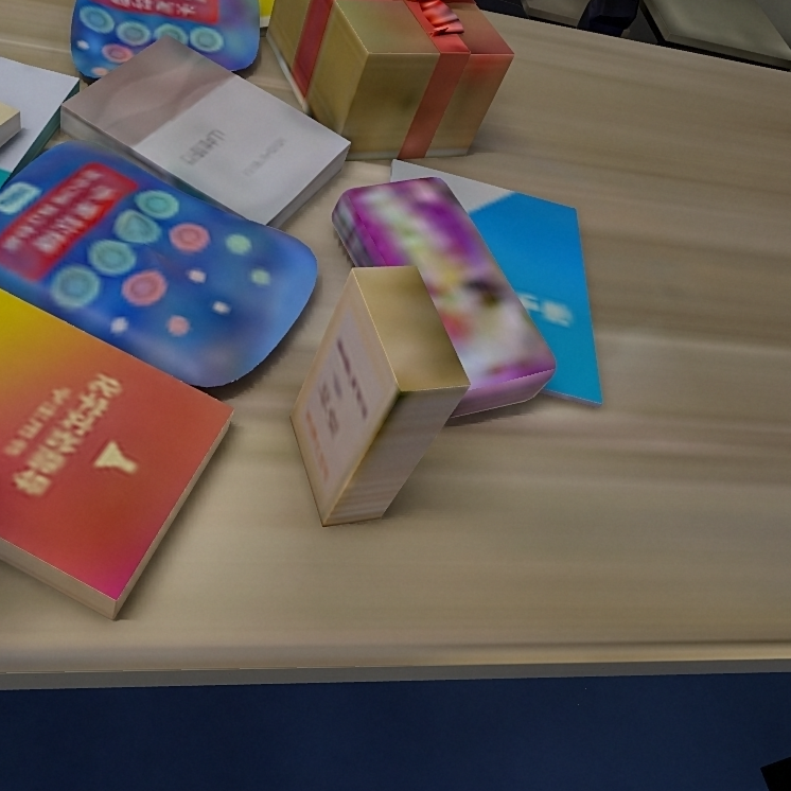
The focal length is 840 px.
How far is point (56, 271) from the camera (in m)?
0.606
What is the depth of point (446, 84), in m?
0.777
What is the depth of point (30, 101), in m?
0.725
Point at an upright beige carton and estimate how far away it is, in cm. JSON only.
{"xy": [347, 426], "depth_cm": 50.9}
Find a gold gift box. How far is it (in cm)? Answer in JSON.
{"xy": [347, 10], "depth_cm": 75.3}
